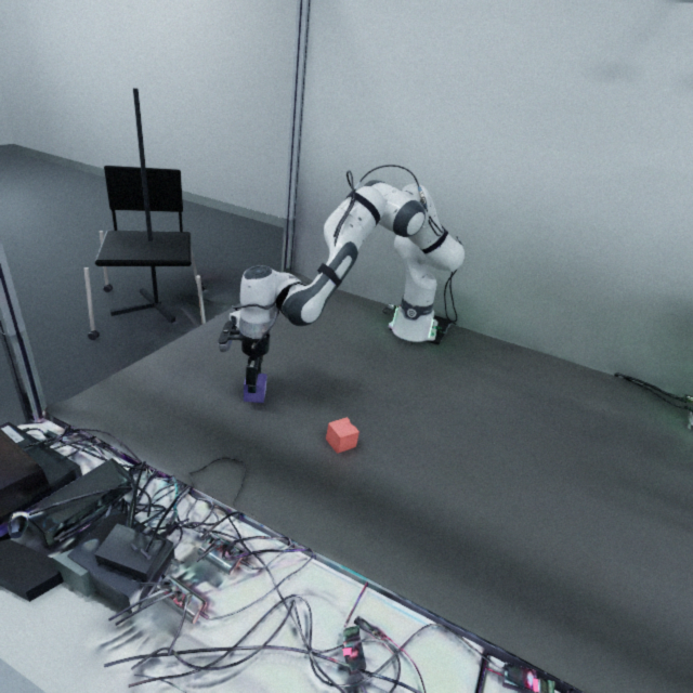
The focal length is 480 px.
* **front-most of point (470, 75), the red block at (343, 433):** The red block at (343, 433).
* **point (448, 145) depth from viewpoint:** 1.67 m.
* **lens-to-point (649, 207) distance:** 1.50 m.
* **line length point (616, 511) to the red block at (343, 433):** 0.71 m.
* **closer one (point (557, 271), point (678, 143)):** Point (678, 143).
* **point (616, 511) vs point (375, 602) nearer:** Point (375, 602).
